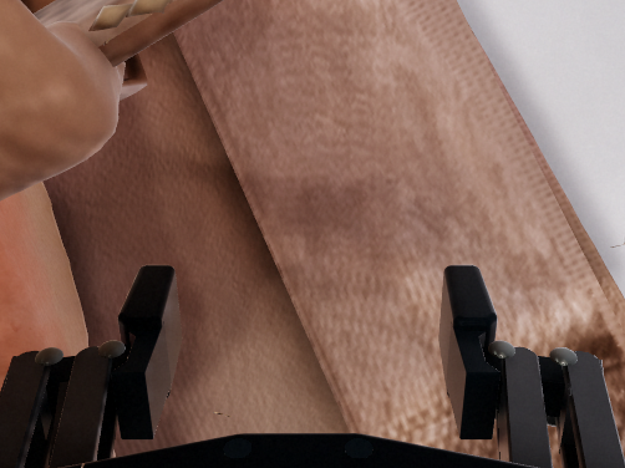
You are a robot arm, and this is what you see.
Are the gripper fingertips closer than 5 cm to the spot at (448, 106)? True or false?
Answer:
false
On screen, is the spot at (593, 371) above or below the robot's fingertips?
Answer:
below
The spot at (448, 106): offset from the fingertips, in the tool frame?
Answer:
right by 3.5 cm; up by 2.0 cm; forward by 6.5 cm
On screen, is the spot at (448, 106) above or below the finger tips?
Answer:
above
